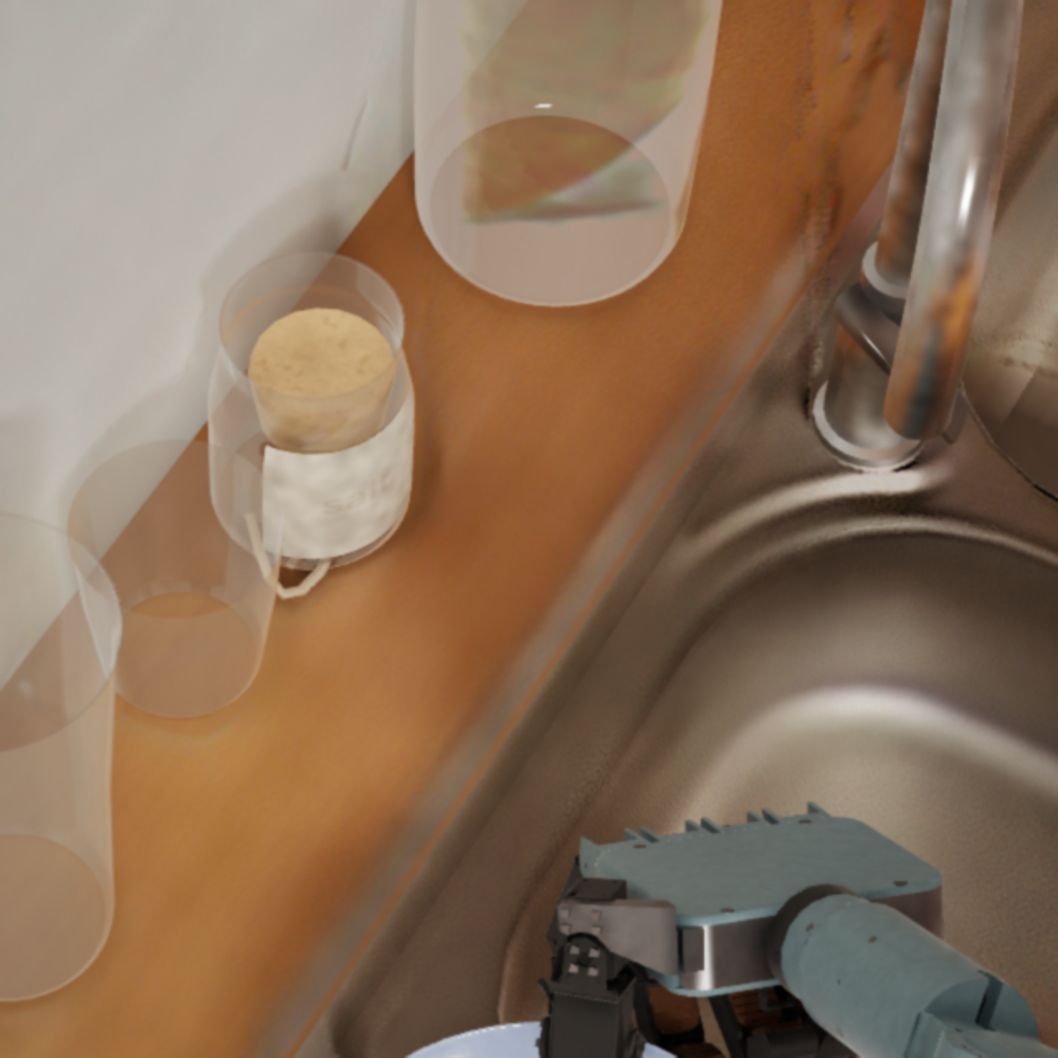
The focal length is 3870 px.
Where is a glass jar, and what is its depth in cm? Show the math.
Position in the image: (347, 447)
Endpoints: (304, 251), (319, 581)
Size in pixels = sqrt((319 - 304)^2 + (581 - 251)^2) = 330 px
Physical size ≈ 14.6 cm
Distance from the camera = focal length * physical size / size in pixels = 3870 * 14.6 / 330 = 171.2 cm
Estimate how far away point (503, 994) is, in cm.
157.6
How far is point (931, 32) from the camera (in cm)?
151.2
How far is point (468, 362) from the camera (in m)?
1.744
